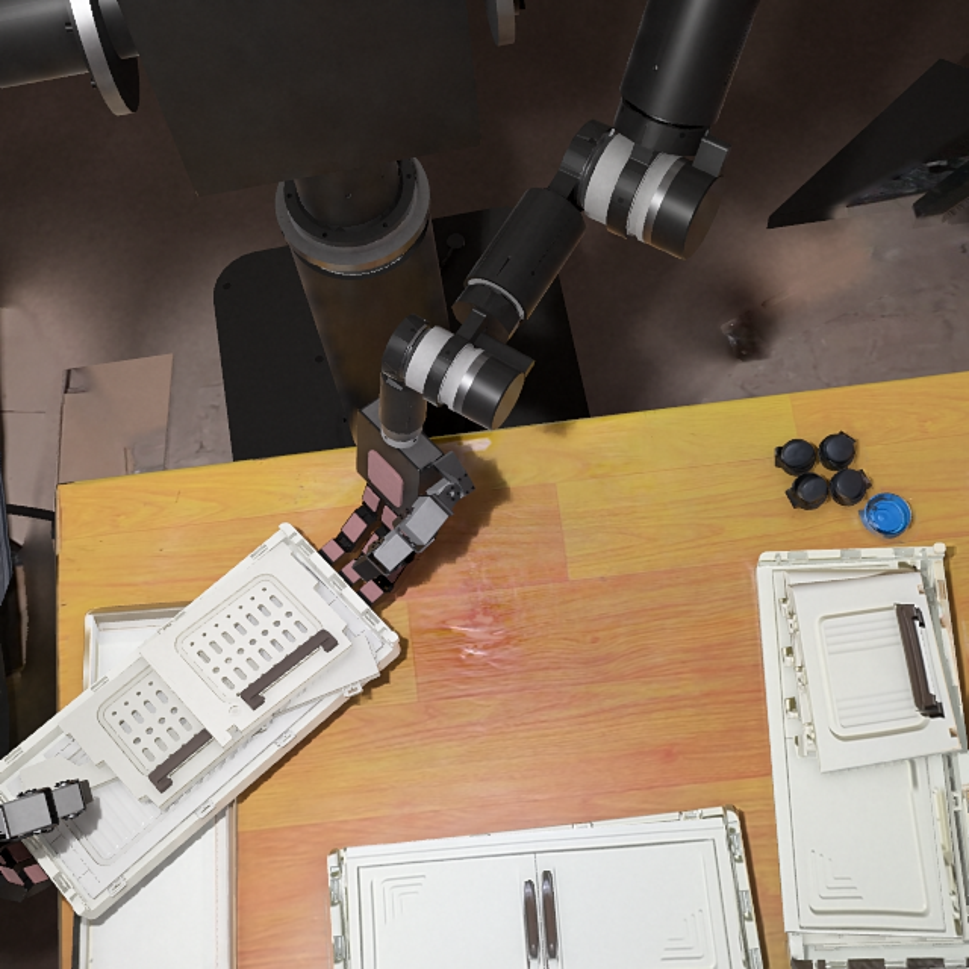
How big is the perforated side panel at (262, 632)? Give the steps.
True size ~ 20.5 cm
Endpoints: (179, 699), (316, 591)
Size in the image = sqrt((316 - 179)**2 + (699 - 591)**2) = 174 px
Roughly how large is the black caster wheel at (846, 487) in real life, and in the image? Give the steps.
True size ~ 5.5 cm
Endpoints: (834, 500), (864, 470)
Size in the image = sqrt((864 - 834)**2 + (500 - 470)**2) = 42 px
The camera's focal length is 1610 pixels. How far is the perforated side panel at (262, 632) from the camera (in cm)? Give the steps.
Depth = focal length * true size / size in the image = 1610 * 20.5 / 174 = 189.7 cm
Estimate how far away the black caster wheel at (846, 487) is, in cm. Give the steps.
Depth = focal length * true size / size in the image = 1610 * 5.5 / 42 = 210.8 cm
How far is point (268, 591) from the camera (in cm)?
195.1
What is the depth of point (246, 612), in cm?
193.6
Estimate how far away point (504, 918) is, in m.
1.824
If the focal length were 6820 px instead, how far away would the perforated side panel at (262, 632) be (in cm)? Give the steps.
Depth = focal length * true size / size in the image = 6820 * 20.5 / 174 = 803.5 cm
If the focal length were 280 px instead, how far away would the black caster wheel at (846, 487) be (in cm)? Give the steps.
Depth = focal length * true size / size in the image = 280 * 5.5 / 42 = 36.7 cm
